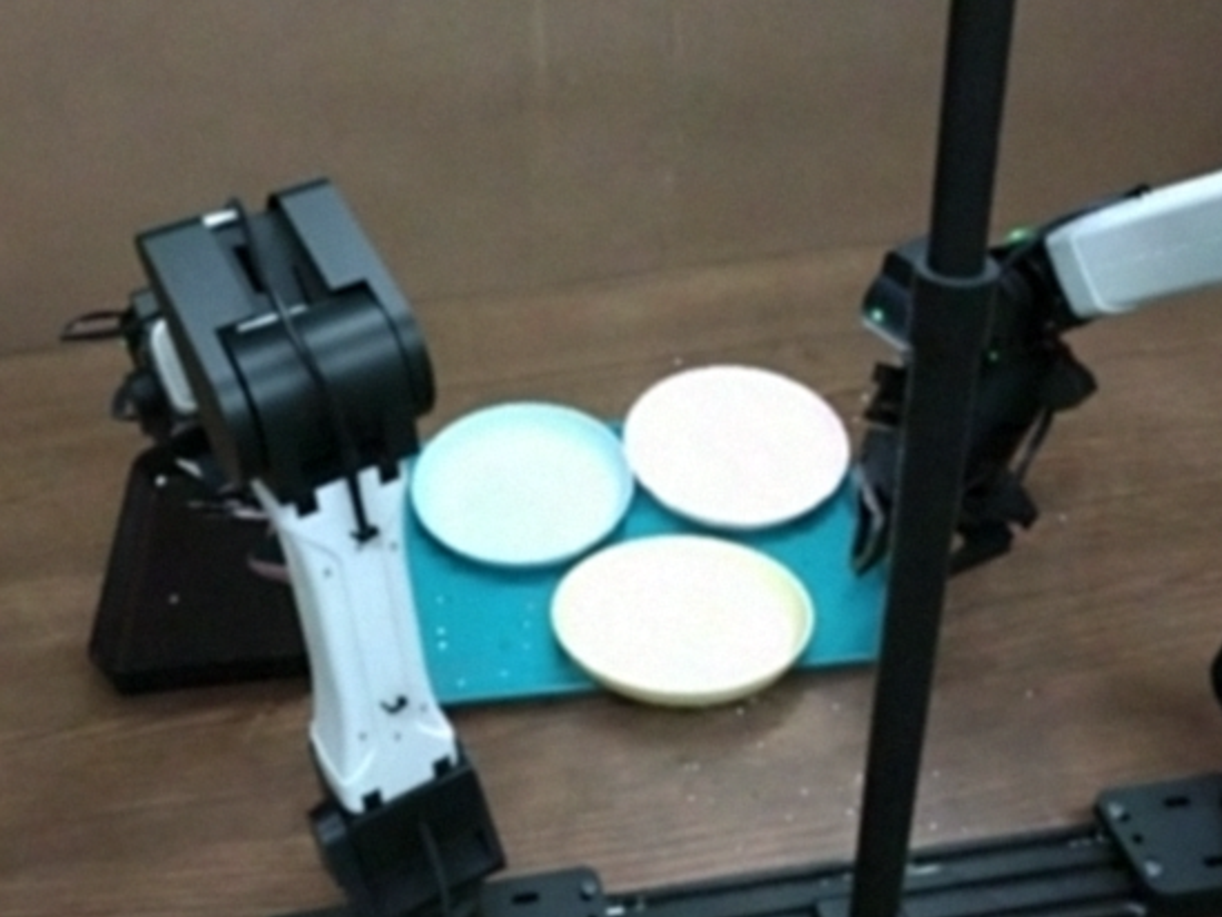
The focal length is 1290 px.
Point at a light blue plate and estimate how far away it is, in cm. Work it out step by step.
Location: (555, 475)
Opposite edges: (411, 487), (632, 487)
Apparent size = 632 - 411 = 221 px
Physical size ≈ 18.4 cm
Depth = focal length × physical size / apparent size = 1290 × 18.4 / 221 = 107.4 cm
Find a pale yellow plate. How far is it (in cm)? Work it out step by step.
Location: (622, 622)
Opposite edges: (554, 620), (811, 620)
Apparent size = 811 - 554 = 257 px
Physical size ≈ 18.3 cm
Depth = focal length × physical size / apparent size = 1290 × 18.3 / 257 = 91.9 cm
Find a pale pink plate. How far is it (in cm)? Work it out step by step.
Location: (773, 426)
Opposite edges: (625, 448), (847, 448)
Apparent size = 847 - 625 = 222 px
Physical size ≈ 18.4 cm
Depth = focal length × physical size / apparent size = 1290 × 18.4 / 222 = 106.9 cm
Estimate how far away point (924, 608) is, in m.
0.557
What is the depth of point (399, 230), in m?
1.342
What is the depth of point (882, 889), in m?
0.655
